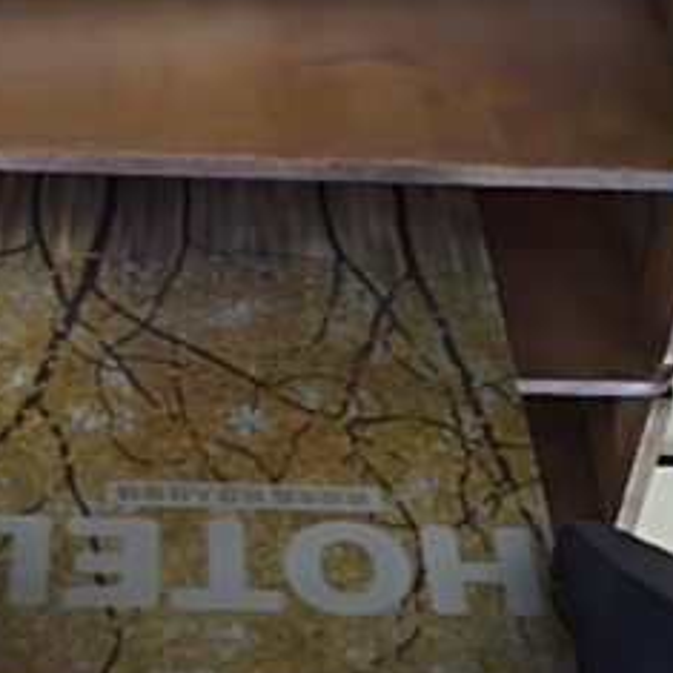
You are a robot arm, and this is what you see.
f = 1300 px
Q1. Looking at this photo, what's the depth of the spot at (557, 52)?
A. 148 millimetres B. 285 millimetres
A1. A.

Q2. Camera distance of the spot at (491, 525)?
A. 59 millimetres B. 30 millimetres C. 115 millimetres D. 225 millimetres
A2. C.

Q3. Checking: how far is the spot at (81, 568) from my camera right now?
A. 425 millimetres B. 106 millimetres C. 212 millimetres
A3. B.

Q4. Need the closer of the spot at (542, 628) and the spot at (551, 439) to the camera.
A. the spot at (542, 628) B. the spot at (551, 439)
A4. A.

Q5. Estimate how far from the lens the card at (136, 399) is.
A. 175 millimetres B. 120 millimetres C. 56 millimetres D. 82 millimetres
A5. B.

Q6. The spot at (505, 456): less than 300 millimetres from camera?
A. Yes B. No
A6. A.

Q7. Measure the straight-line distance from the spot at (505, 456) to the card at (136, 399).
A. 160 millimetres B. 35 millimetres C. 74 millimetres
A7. B.

